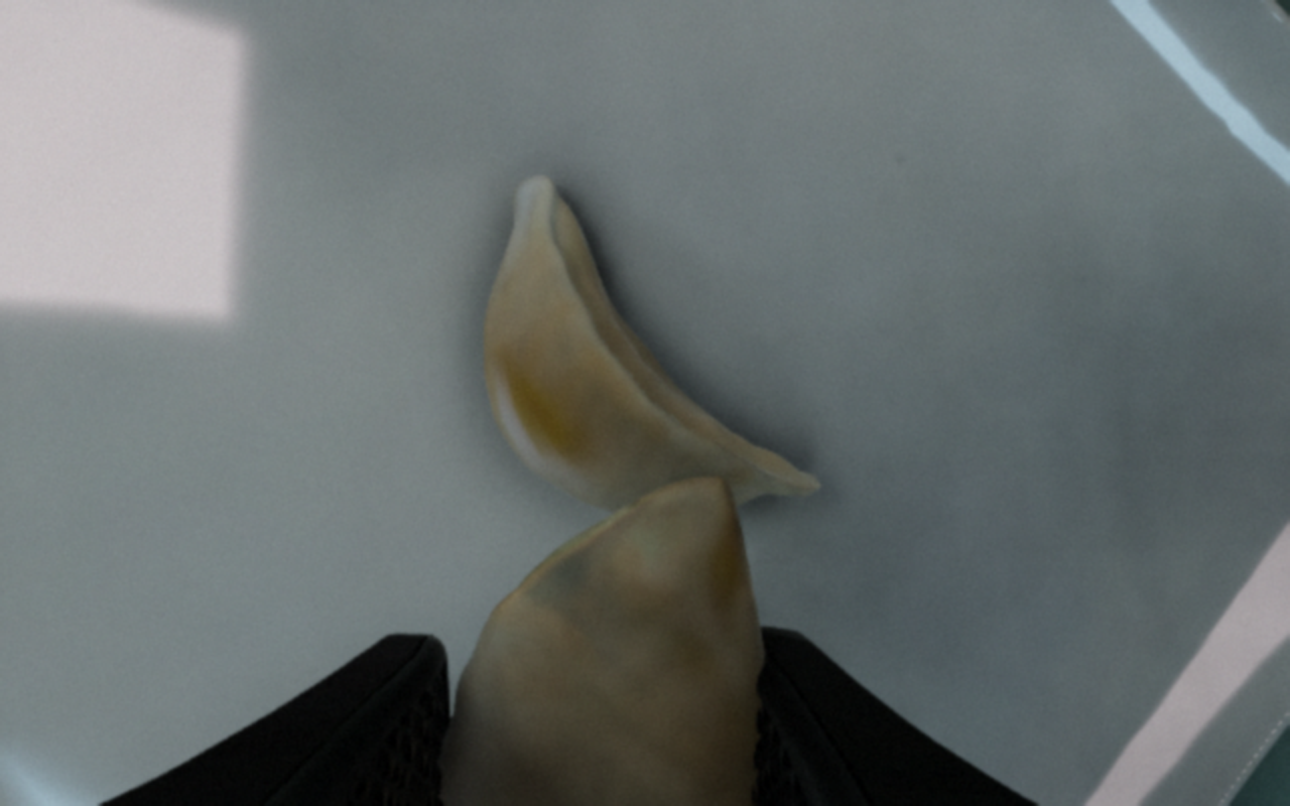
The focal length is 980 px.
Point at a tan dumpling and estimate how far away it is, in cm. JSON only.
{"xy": [629, 410], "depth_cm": 11.8}
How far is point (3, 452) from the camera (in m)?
0.135
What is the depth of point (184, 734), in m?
0.142
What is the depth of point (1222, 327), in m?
0.161
